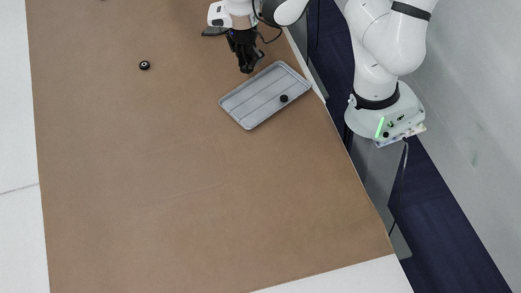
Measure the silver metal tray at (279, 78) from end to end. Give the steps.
Physical span ~ 23.8 cm
Endpoints: (232, 117), (297, 72)
Span in the image = sqrt((297 - 232)**2 + (117 - 72)**2) = 79 px
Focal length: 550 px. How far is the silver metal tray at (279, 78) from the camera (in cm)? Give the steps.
Distance from the camera = focal length * physical span / span in the image = 550 * 23.8 / 79 = 165.7 cm
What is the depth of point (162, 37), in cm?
175.1
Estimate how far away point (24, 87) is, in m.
1.70
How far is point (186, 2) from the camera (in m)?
1.83
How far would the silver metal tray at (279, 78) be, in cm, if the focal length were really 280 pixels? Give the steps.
Distance from the camera = focal length * physical span / span in the image = 280 * 23.8 / 79 = 84.4 cm
